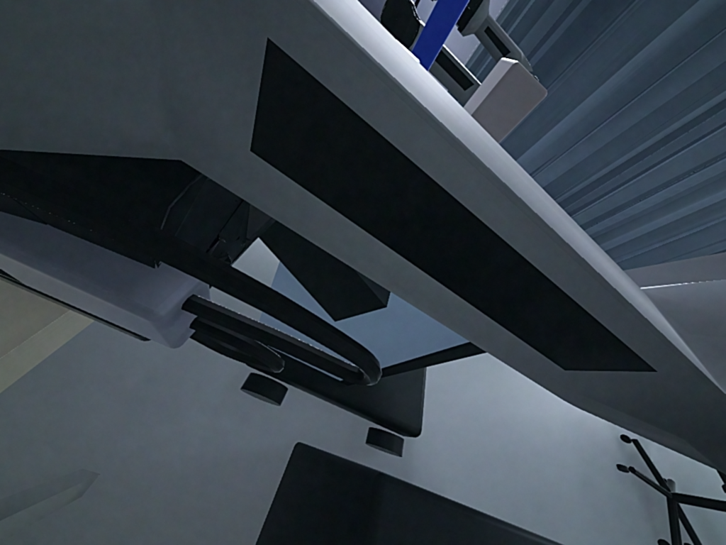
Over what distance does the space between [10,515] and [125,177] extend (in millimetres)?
629

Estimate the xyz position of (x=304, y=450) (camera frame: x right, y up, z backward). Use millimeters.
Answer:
(-172, -522, -619)

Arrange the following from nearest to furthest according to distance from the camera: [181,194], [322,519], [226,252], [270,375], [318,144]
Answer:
[318,144] < [181,194] < [226,252] < [322,519] < [270,375]

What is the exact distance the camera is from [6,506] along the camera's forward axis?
31.6cm

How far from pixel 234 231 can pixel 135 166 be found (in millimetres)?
59

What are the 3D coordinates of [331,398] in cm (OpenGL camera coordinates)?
(-10.8, -43.0, -72.0)

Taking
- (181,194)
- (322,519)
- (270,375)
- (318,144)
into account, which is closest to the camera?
(318,144)

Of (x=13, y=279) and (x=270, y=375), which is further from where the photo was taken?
(x=270, y=375)

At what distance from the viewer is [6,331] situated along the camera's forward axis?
0.354 ft

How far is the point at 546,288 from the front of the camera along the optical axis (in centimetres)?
4.7

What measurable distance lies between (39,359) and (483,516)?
0.608 meters

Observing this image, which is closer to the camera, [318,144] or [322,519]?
[318,144]

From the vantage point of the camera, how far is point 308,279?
0.297 metres

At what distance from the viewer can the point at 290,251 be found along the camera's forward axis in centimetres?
26.5

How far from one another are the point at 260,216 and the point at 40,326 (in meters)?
0.133

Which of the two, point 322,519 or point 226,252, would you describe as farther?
point 322,519

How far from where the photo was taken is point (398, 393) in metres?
0.826

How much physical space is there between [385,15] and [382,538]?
33.51 inches

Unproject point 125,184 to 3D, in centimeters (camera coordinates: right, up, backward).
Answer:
(-6.8, 2.5, -6.1)

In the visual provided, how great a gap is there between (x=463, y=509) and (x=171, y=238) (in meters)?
0.563

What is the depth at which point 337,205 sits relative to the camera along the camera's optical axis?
46 millimetres

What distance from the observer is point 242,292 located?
5.3 cm

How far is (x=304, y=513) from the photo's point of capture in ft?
1.462
